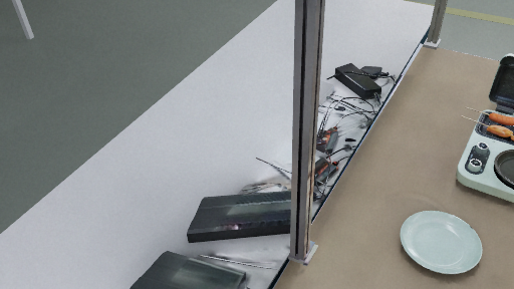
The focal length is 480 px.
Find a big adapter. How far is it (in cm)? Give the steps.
Position in the image: (353, 83)
Edge pixels: (351, 91), (363, 75)
Size in pixels = √((363 - 351)² + (91 - 75)²) = 20 px
Physical size ≈ 7.3 cm
Depth = focal length × physical size / size in pixels = 480 × 7.3 / 20 = 175.2 cm
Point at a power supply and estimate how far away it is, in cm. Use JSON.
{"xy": [264, 213], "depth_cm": 130.2}
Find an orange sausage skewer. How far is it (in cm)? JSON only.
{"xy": [503, 118], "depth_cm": 150.7}
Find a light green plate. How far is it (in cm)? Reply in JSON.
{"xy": [456, 255], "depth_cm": 120.9}
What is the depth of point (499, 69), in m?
1.508
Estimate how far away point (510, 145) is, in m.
1.440
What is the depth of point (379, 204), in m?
1.353
